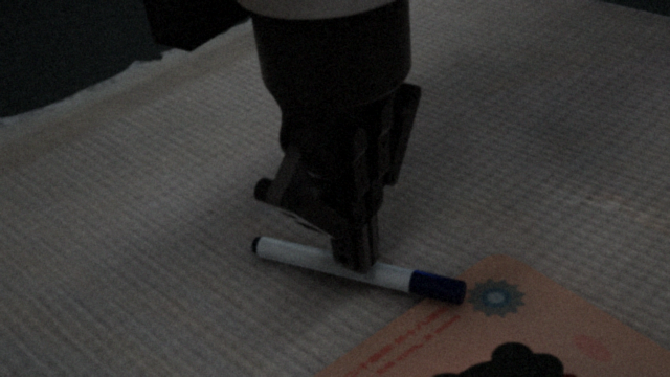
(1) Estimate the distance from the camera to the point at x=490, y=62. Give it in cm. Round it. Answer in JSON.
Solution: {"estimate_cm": 71}
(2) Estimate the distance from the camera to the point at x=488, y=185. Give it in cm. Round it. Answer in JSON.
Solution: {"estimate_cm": 55}
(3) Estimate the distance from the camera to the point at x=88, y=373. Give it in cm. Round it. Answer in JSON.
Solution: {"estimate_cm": 44}
